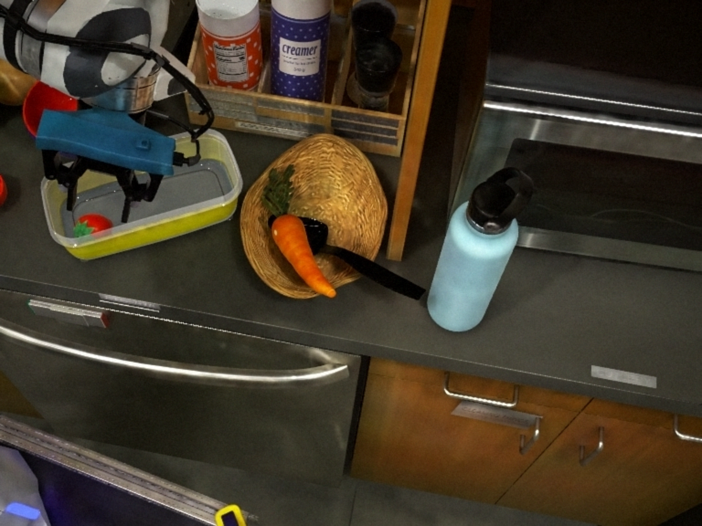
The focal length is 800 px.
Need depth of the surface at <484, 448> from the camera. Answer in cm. about 131.5 cm
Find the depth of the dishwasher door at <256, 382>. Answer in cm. about 102.4 cm
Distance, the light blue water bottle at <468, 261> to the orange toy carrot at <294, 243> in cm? about 21.9 cm
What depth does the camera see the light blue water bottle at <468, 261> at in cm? about 82.9 cm
